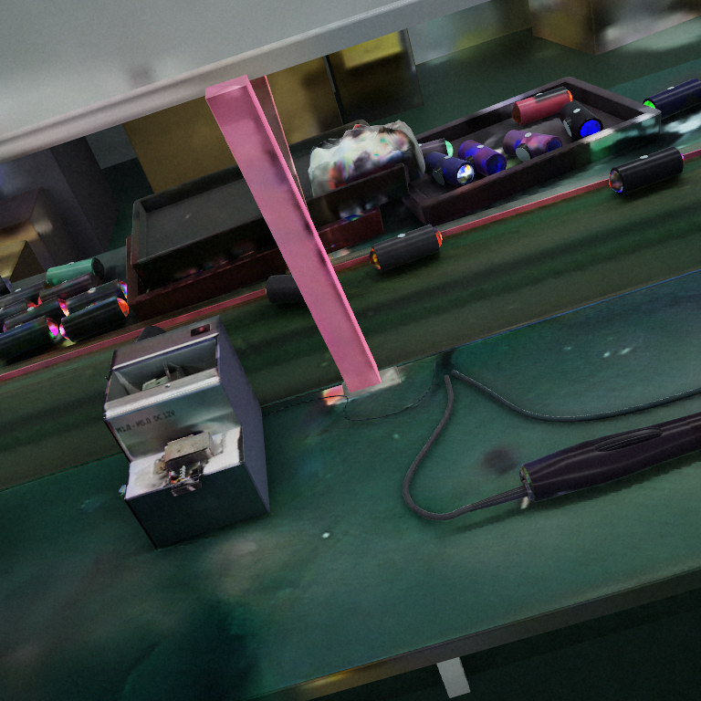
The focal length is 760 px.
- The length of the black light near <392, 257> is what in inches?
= 4.5
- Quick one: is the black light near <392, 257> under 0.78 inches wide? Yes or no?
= No.
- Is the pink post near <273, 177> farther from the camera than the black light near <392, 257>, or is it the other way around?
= black light
